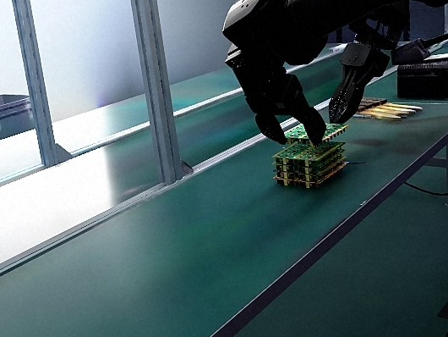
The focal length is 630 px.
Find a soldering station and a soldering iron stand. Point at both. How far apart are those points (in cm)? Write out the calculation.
Soldering station: at (412, 78), depth ≈ 176.3 cm
Soldering iron stand: at (404, 55), depth ≈ 177.6 cm
Gap across the image ≈ 6.8 cm
Depth gap = 177.6 - 176.3 = 1.3 cm
Distance = √(gap across the image² + depth gap²) = √(6.8² + 1.3²) = 6.9 cm
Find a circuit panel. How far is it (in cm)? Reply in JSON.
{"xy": [314, 154], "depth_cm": 119.0}
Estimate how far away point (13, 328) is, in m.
0.81
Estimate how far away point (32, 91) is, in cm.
148.4
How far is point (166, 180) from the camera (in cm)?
128.6
